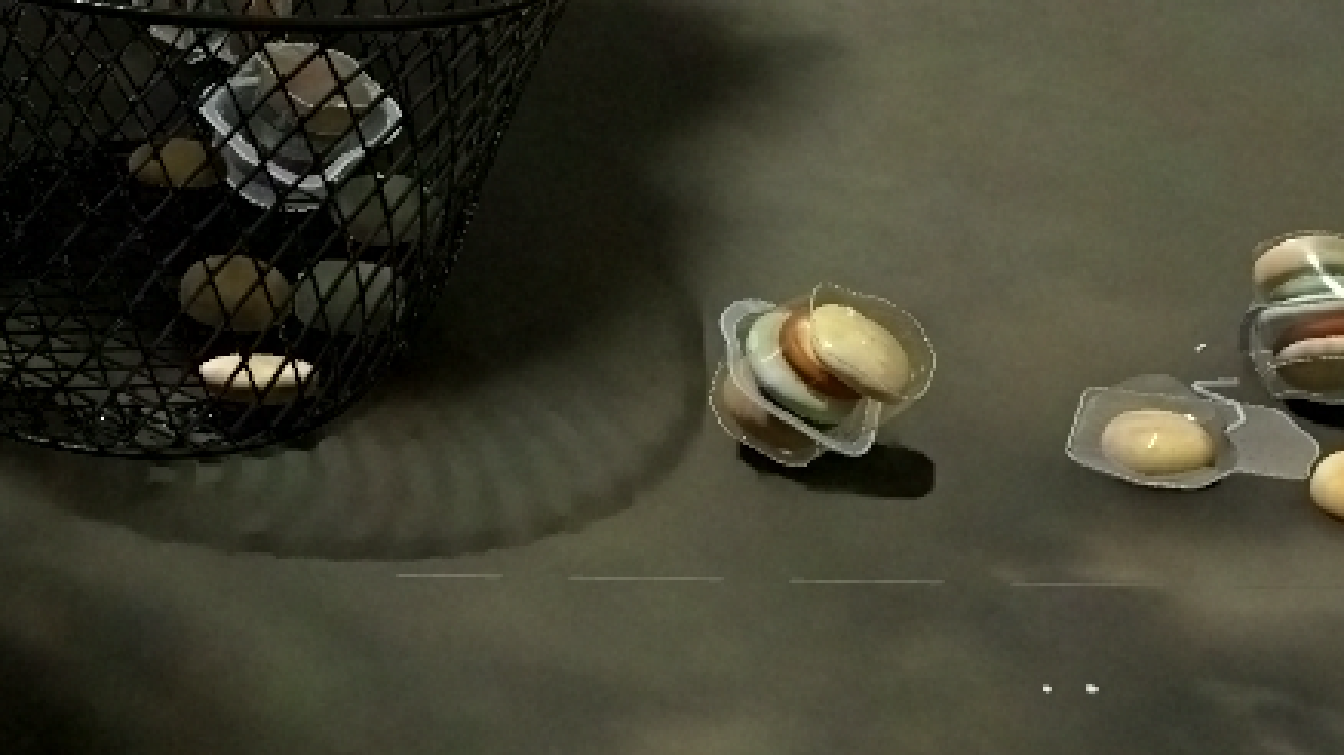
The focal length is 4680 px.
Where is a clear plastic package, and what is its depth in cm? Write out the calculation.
Pixel: (1324, 336)
Endpoints: (1315, 401), (1329, 233)
Size in pixels = √((1329 − 1315)² + (401 − 233)²) = 169 px
Actual size ≈ 3.6 cm
Distance from the camera = focal length × actual size / size in pixels = 4680 × 3.6 / 169 = 99.7 cm
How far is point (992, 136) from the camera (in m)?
1.12
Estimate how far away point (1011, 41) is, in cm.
117.7
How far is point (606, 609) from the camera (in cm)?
91.2
